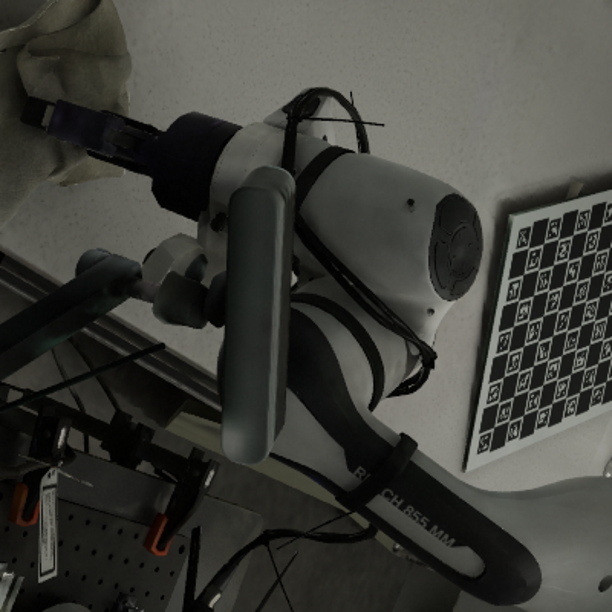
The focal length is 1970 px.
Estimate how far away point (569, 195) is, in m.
2.178
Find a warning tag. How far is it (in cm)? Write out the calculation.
Position in the image: (51, 496)
Edges: (47, 473), (47, 579)
Size in the image = 579 - 473 = 106 px
Real size ≈ 9.2 cm
Depth = focal length × real size / size in the image = 1970 × 9.2 / 106 = 171.0 cm
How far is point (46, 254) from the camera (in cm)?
158.1
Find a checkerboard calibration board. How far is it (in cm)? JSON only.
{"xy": [582, 346], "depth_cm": 227.9}
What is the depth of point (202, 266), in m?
1.195
